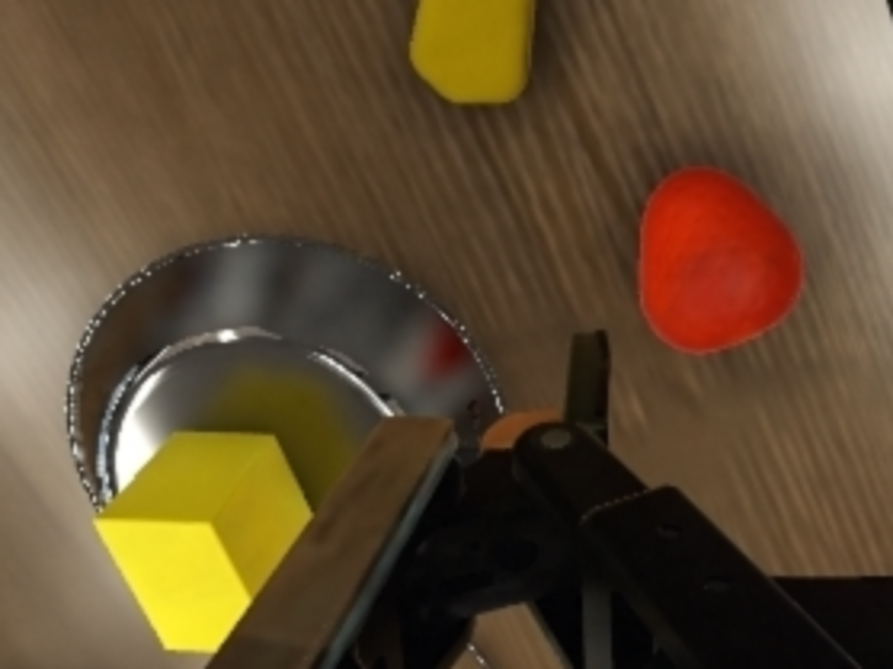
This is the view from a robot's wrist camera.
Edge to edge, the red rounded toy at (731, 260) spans 3.9 cm.
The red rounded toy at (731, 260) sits 20.3 cm from the camera.
